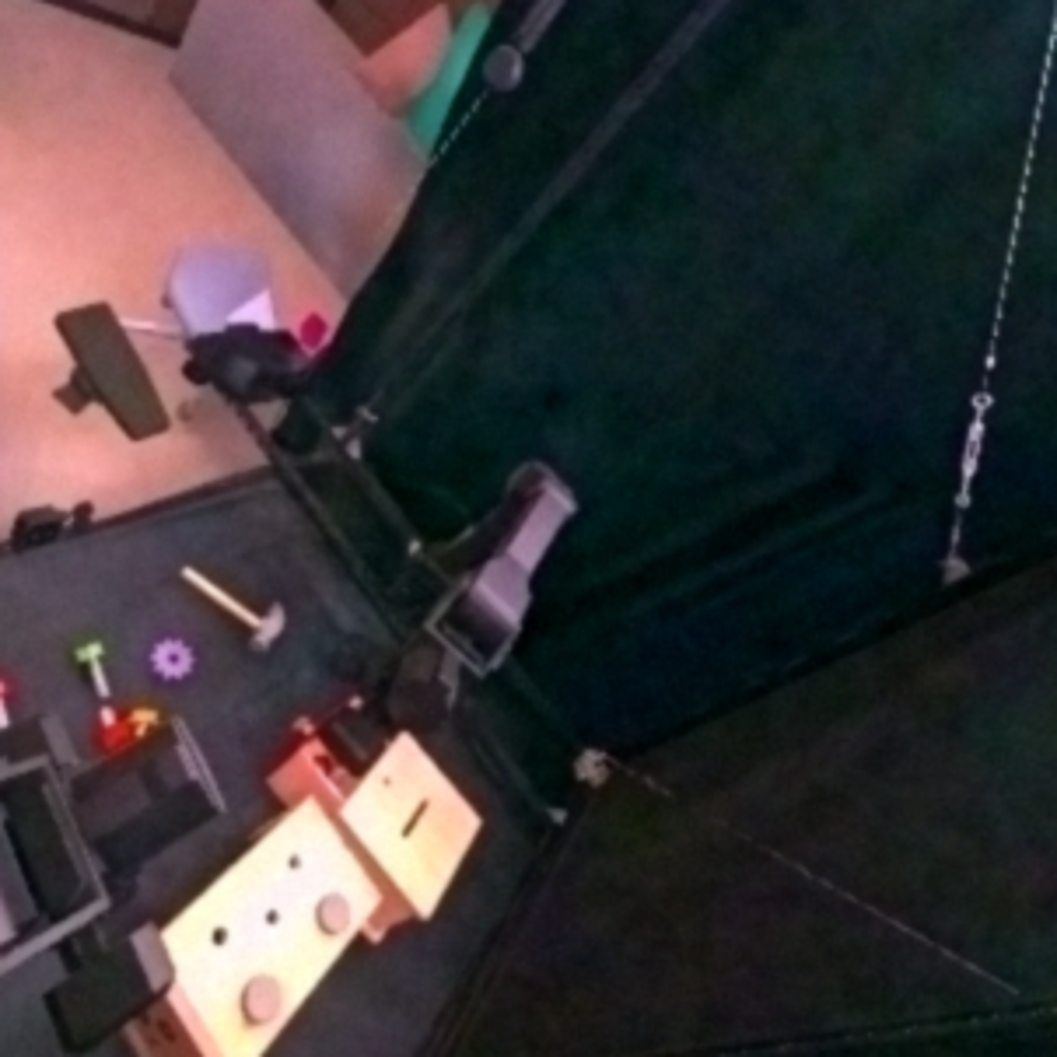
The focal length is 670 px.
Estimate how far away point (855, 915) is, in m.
0.52
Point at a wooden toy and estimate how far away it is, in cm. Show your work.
Pixel: (299, 866)
Opposite edges: (184, 910), (301, 1000)
Apparent size = √((301 - 184)² + (1000 - 910)²) = 148 px
True size ≈ 13.1 cm
Depth = focal length × true size / apparent size = 670 × 13.1 / 148 = 59.3 cm
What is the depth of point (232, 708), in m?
0.85
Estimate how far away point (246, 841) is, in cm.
76.3
